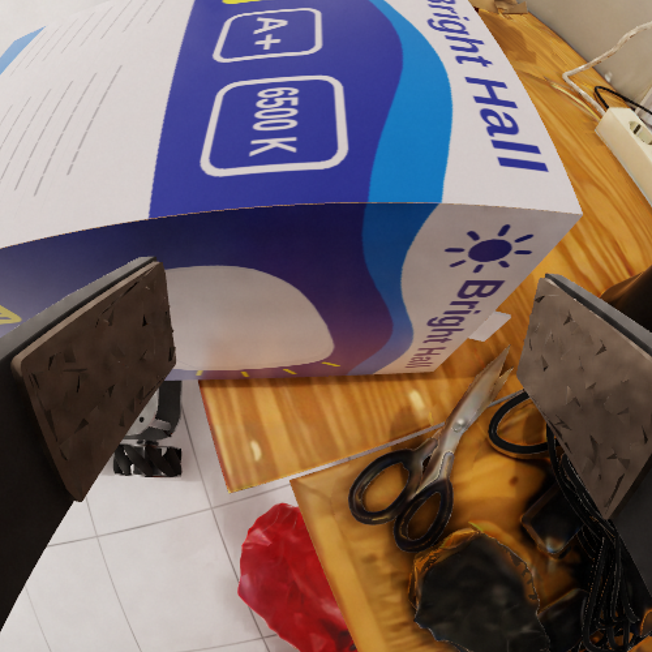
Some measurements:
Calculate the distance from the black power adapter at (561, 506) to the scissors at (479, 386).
around 9.9cm

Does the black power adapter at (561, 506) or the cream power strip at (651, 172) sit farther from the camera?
the cream power strip

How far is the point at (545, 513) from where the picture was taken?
around 19.9cm

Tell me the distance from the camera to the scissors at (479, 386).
around 24.3cm

